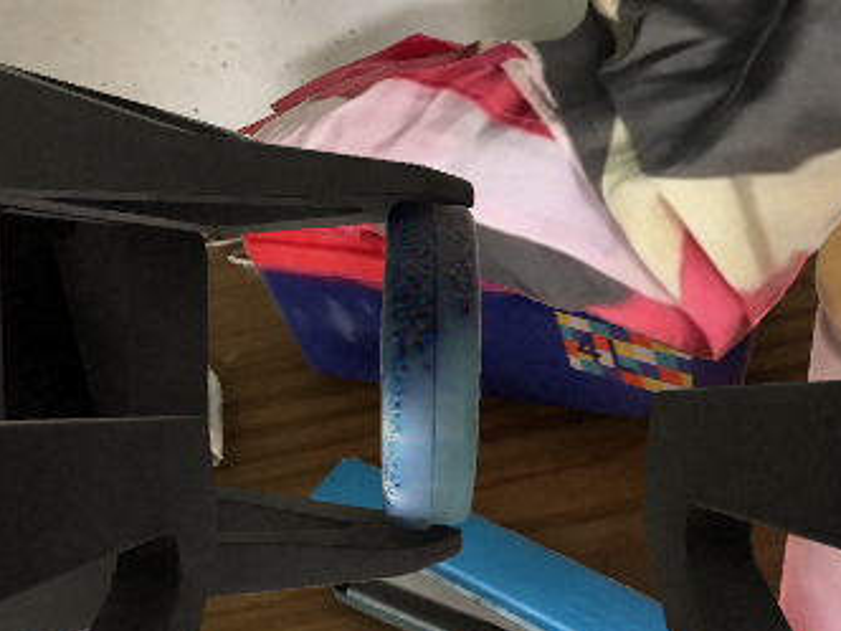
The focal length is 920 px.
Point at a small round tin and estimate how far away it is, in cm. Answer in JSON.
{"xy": [416, 264], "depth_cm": 10.7}
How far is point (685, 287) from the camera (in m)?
0.36
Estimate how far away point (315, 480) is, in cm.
48.0
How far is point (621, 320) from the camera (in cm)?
38.7
